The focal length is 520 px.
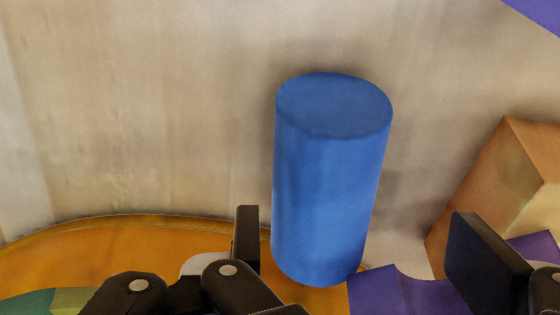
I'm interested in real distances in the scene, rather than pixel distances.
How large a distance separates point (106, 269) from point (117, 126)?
0.060m

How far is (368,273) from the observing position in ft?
0.662

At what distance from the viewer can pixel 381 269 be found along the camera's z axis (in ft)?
0.659

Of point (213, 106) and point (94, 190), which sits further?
point (94, 190)

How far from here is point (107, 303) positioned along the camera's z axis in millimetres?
99

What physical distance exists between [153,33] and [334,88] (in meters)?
0.065

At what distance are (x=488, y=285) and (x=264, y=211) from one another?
114 millimetres

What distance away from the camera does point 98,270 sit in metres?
0.211

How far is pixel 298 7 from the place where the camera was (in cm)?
17.0

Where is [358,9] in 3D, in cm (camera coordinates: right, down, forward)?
(2.6, -4.9, 17.1)

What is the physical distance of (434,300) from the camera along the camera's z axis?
0.660 feet

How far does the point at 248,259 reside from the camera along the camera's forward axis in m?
0.122

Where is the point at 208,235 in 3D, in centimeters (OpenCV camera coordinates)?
(-3.2, 3.4, 22.8)

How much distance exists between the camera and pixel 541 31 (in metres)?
0.178

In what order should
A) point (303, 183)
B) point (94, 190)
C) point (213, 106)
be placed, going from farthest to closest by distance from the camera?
point (94, 190) > point (213, 106) > point (303, 183)

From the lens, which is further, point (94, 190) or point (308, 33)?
point (94, 190)

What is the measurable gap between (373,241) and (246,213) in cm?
11.6
